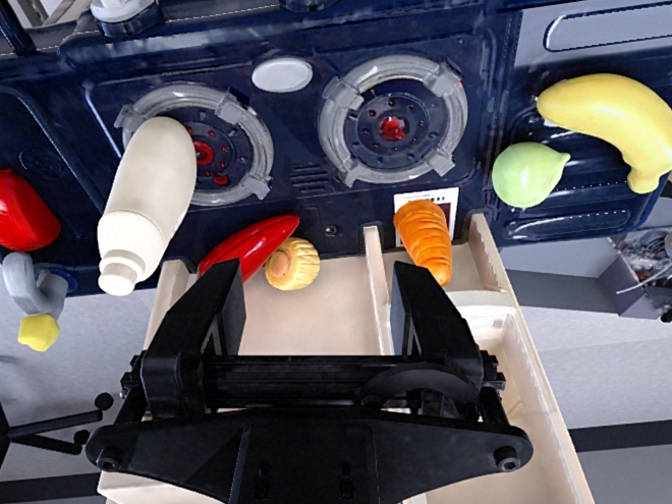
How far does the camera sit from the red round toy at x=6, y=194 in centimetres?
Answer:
29.7
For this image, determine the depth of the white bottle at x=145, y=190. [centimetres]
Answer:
20.7
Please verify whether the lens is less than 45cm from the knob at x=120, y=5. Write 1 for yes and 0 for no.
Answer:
1
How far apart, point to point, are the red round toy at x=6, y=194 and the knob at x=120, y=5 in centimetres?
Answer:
15.3
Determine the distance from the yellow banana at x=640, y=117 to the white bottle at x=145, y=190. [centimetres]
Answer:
23.4
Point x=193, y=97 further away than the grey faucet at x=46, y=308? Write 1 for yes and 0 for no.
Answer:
0
